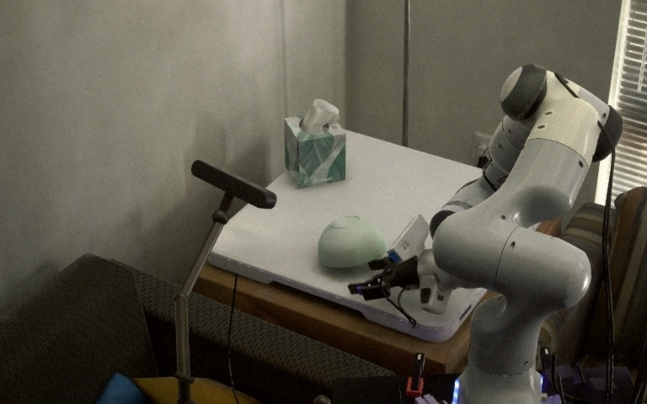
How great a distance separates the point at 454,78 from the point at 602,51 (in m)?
0.438

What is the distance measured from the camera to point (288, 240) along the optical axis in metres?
2.903

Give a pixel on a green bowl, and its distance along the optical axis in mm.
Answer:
(359, 238), 2751 mm

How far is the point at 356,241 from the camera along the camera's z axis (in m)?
2.748

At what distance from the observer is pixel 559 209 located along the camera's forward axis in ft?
6.827

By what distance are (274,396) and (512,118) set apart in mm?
825

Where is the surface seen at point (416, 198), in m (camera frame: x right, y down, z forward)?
(0.215, -0.009, 3.042)

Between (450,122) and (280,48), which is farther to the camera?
(450,122)

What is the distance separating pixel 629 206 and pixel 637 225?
47 mm

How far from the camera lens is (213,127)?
3195 millimetres

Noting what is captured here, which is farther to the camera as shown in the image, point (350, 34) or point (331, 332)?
point (350, 34)

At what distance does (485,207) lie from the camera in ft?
6.785

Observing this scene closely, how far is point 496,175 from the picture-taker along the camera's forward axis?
100.28 inches

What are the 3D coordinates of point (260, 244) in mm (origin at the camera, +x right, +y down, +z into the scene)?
(-138, 93, 2890)

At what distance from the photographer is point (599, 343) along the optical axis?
291.1cm

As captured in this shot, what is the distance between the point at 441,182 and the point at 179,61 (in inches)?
26.48

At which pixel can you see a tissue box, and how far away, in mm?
[302, 162], 3040 mm

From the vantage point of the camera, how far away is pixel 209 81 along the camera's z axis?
312.0 centimetres

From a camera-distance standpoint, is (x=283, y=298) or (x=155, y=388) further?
(x=283, y=298)
